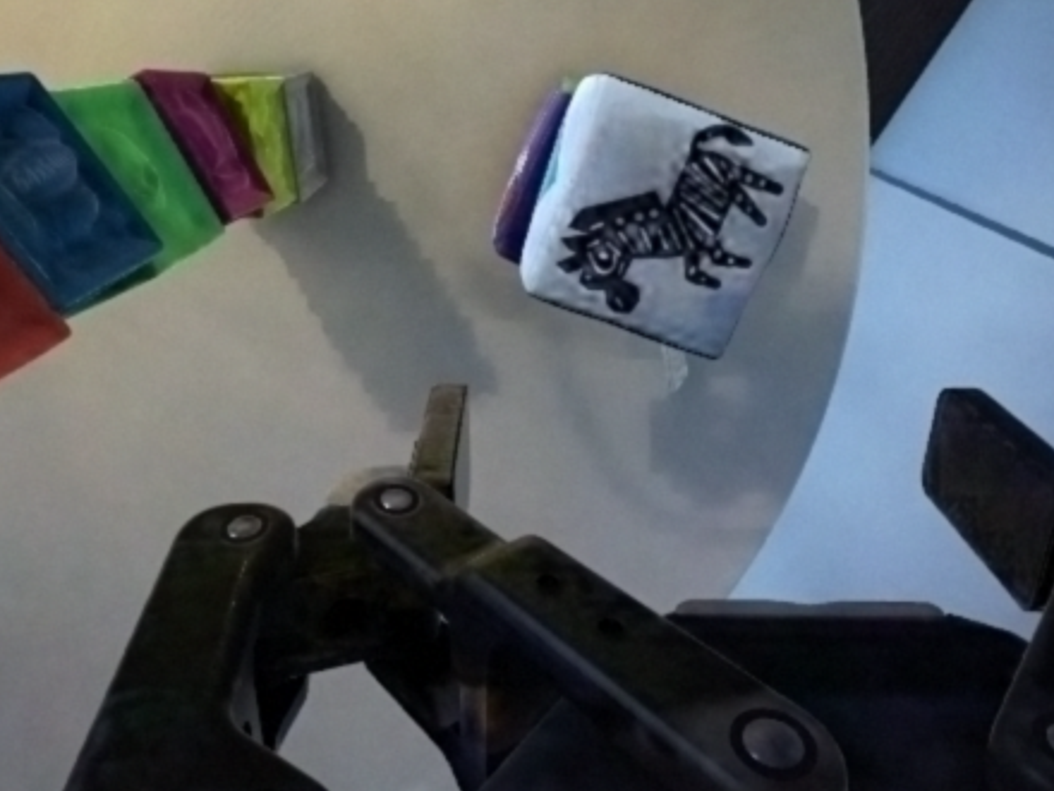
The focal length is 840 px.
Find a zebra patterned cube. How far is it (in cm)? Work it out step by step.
Pixel: (626, 171)
Endpoints: (539, 196), (759, 280)
Apparent size = √((759 - 539)² + (280 - 196)²) = 235 px
Actual size ≈ 8.2 cm
Distance from the camera = focal length × actual size / apparent size = 840 × 8.2 / 235 = 29.3 cm
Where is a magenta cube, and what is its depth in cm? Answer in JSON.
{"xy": [209, 121], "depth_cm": 30.5}
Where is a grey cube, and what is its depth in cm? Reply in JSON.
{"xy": [305, 185], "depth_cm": 40.3}
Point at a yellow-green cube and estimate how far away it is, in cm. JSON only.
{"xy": [259, 133], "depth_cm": 34.5}
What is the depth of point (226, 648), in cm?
8.5
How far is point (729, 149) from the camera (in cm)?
27.4
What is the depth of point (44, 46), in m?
0.418
